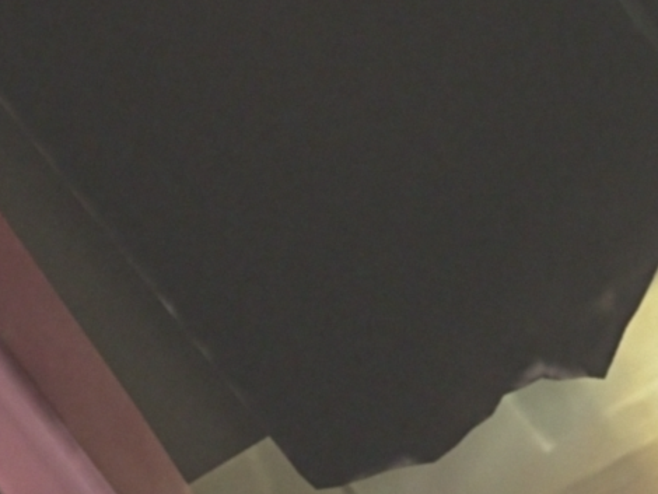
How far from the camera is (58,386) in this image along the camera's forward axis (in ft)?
0.448

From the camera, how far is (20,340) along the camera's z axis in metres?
0.134

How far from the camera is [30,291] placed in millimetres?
144

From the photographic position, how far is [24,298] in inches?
5.56

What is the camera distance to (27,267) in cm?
14.7

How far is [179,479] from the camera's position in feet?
0.520
